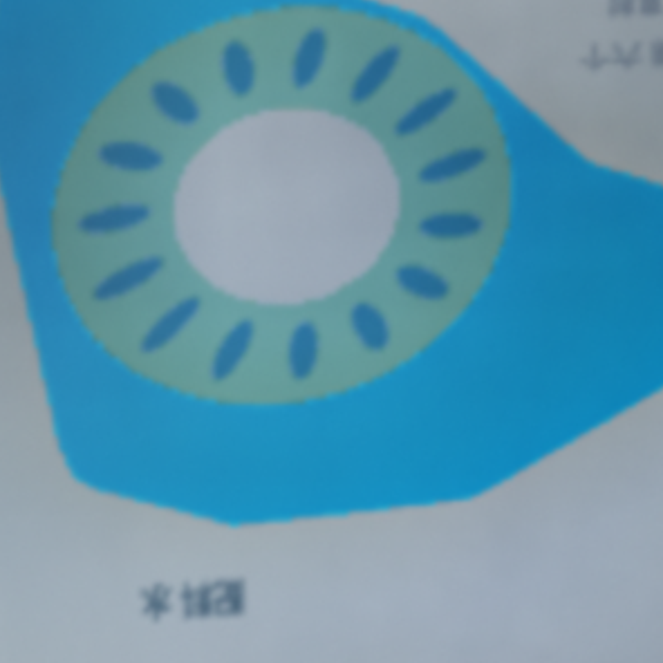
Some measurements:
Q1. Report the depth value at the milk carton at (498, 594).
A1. 6.6 centimetres.

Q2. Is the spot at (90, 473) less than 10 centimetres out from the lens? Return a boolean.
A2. True

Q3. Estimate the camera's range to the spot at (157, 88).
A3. 6.4 centimetres.

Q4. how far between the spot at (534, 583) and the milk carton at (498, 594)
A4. 0.2 centimetres.

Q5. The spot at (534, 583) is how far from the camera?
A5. 6.6 centimetres.

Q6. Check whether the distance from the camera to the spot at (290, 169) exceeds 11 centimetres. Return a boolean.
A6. False

